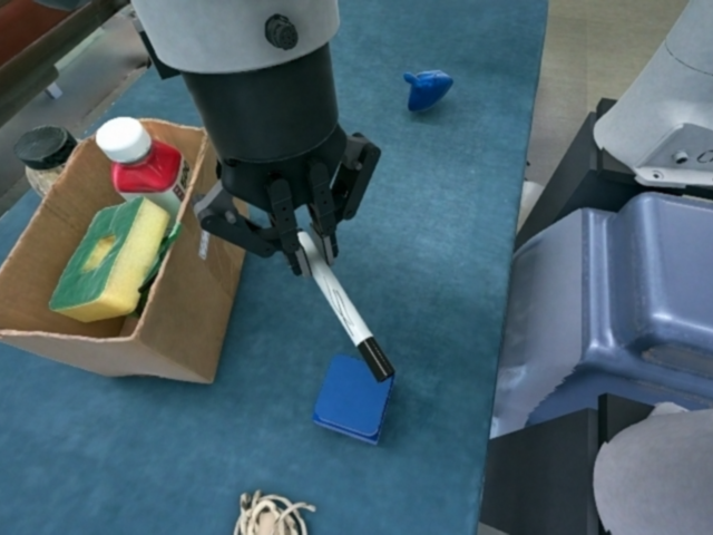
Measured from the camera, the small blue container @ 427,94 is 560 millimetres away.
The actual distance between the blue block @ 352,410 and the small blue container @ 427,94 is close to 471 millimetres.
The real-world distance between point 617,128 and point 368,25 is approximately 530 millimetres.
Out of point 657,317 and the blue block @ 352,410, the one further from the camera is point 657,317.
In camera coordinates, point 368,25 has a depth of 768 millimetres.
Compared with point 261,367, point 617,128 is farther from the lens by 106 millimetres.
